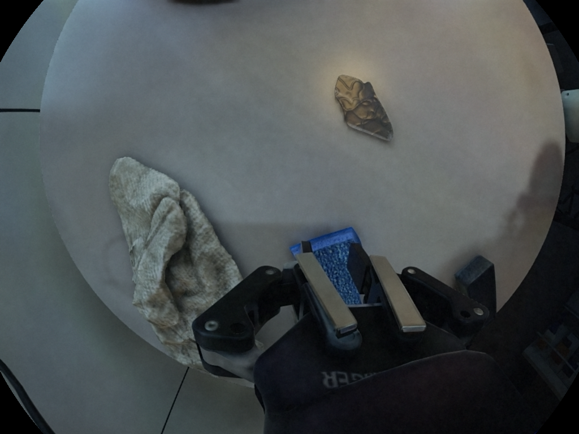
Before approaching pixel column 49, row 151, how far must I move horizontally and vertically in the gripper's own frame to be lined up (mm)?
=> In the gripper's frame, pointing the fingers straight at pixel column 49, row 151 calls for a shift of 395 millimeters to the left and 115 millimeters up.
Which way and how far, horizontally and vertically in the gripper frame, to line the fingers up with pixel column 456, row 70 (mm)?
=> Go 155 millimeters to the right and 184 millimeters up.
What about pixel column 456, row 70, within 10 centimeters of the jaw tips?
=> no
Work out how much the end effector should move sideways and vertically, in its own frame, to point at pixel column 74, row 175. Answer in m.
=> In the gripper frame, pointing the fingers straight at pixel column 74, row 175 calls for a shift of 0.319 meters to the left and 0.071 meters up.
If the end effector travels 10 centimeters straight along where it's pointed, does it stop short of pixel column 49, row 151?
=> no
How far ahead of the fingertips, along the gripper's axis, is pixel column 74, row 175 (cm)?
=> Looks like 5.9 centimeters.
